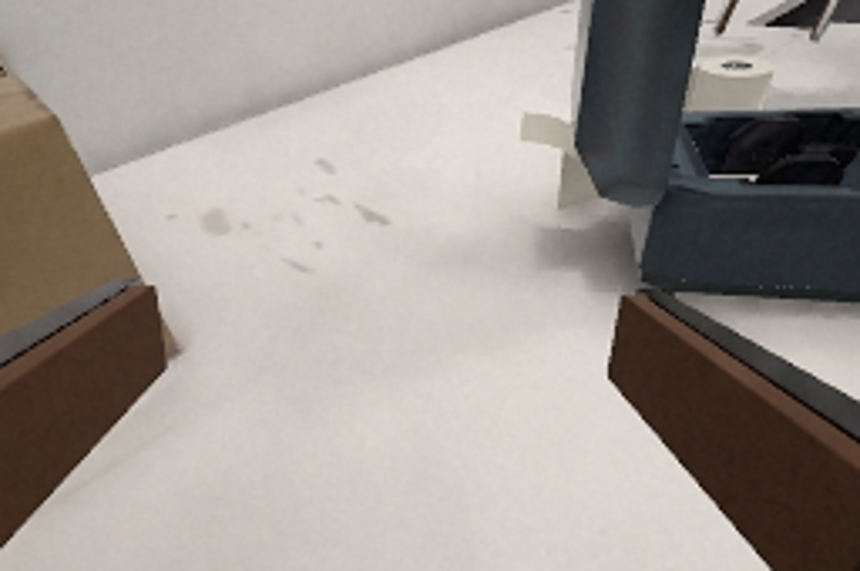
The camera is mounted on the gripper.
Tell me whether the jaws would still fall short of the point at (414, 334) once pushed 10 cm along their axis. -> Yep.
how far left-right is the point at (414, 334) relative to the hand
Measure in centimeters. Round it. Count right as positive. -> 2
